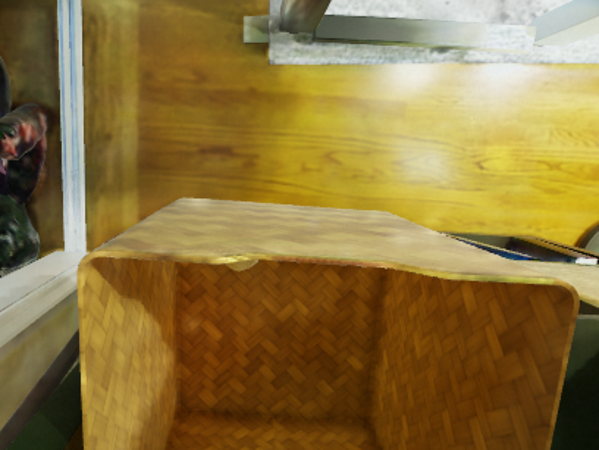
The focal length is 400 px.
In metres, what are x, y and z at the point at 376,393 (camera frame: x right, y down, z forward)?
(0.107, 0.248, 0.599)

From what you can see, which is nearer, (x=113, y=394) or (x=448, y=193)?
(x=113, y=394)

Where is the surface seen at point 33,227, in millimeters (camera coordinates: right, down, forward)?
(-893, 8, 1203)

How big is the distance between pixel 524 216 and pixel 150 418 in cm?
135.8

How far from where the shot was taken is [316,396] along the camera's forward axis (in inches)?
23.97

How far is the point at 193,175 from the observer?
1.25m

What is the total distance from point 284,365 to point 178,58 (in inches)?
39.32

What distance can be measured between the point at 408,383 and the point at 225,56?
41.96 inches

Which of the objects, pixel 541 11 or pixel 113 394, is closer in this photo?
pixel 113 394

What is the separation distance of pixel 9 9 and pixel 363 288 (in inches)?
51.91

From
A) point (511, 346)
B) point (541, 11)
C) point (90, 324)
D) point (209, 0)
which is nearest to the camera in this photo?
point (90, 324)

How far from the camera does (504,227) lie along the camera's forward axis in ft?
4.64

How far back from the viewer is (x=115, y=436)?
29.4 centimetres

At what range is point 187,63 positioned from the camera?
119.4cm

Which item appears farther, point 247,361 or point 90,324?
point 247,361

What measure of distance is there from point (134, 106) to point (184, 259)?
3.717 ft

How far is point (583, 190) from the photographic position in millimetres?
1428

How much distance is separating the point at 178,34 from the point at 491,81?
3.177ft

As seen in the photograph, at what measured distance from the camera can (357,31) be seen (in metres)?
1.17

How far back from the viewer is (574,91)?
53.92 inches

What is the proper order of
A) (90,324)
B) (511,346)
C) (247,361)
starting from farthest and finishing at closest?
1. (247,361)
2. (511,346)
3. (90,324)

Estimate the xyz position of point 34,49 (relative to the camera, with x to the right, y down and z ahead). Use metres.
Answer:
(-0.818, -0.538, 1.123)

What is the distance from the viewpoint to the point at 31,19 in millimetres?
1109
